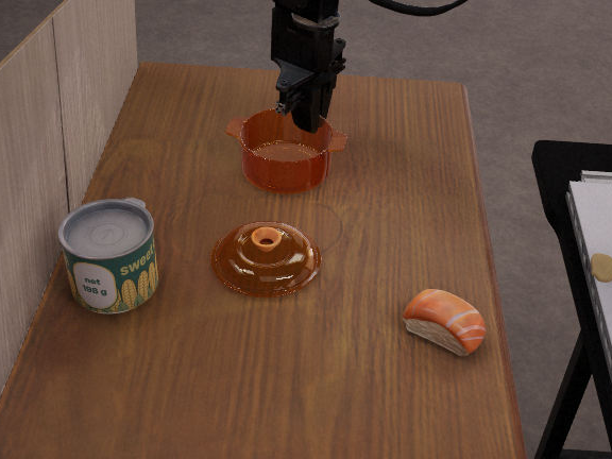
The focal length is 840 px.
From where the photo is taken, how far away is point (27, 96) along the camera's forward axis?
1.897 feet

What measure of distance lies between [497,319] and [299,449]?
191 millimetres

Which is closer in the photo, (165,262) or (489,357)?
(489,357)

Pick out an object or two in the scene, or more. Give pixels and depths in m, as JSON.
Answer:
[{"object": "clear orange pot", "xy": [302, 153], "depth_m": 0.779}, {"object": "clear orange cover", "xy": [257, 250], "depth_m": 0.658}, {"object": "grey can lid", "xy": [94, 221], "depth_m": 0.626}]

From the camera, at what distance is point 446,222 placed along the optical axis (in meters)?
0.716

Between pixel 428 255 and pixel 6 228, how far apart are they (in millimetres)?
322

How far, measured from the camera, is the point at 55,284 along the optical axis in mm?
646

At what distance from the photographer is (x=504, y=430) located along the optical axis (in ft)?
1.822

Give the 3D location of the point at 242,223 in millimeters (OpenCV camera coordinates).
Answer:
(-53, -5, 706)

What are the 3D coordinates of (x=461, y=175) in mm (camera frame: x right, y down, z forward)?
(143, -49, 767)

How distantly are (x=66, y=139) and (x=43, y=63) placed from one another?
0.261 ft

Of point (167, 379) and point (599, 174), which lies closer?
point (167, 379)

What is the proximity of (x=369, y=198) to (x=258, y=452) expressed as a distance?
27.6cm

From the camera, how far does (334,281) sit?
658mm

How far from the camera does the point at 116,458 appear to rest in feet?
1.745

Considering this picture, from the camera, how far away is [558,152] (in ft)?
2.853

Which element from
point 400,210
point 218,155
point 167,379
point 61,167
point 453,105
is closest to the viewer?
point 167,379

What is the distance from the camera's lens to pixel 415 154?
0.790 m
